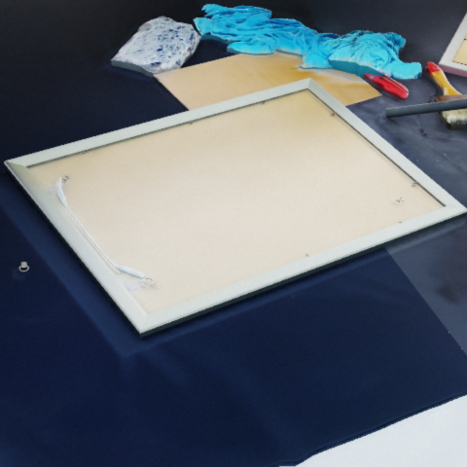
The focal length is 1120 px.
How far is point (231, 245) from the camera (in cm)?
156.7
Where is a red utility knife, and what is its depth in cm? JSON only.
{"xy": [389, 89], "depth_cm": 192.7}
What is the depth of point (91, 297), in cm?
148.1
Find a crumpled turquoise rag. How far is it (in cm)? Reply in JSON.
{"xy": [346, 51], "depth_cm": 196.5}
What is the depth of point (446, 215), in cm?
165.1
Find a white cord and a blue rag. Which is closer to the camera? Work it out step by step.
White cord: at (125, 269), depth ≈ 149.5 cm
Blue rag: at (217, 23), depth ≈ 204.3 cm
Compare the depths: 149.5 < 204.3
Answer: white cord
